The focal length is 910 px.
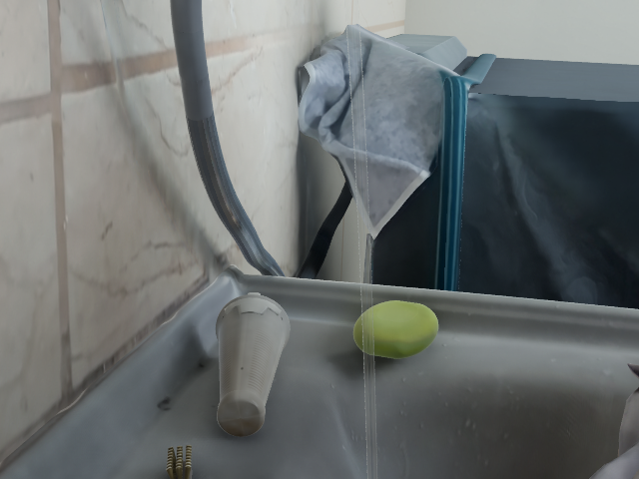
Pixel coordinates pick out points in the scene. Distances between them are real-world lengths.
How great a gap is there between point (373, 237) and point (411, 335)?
1.059ft

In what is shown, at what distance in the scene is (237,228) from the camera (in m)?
0.689

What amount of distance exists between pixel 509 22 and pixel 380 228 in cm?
95.5

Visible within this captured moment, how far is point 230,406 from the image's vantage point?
0.551 m

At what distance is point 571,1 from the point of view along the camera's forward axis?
1.752m

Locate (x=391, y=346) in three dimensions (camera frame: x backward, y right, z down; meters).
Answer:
(-0.666, 0.053, 0.078)

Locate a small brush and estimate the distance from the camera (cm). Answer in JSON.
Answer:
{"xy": [173, 467], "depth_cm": 49.9}

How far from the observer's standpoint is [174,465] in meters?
0.505

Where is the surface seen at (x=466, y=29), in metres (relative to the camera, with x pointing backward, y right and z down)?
(-1.808, 0.293, -0.418)

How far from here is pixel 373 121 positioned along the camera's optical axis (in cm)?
96.7

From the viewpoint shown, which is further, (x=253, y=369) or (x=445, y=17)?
(x=445, y=17)

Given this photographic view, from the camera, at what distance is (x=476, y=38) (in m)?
1.808

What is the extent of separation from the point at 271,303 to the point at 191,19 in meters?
0.227

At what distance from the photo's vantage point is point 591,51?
5.797 ft

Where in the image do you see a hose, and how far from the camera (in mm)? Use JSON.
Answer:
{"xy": [250, 239], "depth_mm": 717}

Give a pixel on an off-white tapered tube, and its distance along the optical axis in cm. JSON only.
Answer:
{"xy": [243, 347], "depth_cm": 60.0}

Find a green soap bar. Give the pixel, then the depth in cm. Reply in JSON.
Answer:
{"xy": [419, 330], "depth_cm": 68.1}

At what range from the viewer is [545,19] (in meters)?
1.771

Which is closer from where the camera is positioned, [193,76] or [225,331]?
[193,76]

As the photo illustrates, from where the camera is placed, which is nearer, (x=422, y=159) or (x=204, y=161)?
(x=204, y=161)

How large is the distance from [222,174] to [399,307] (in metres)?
0.187
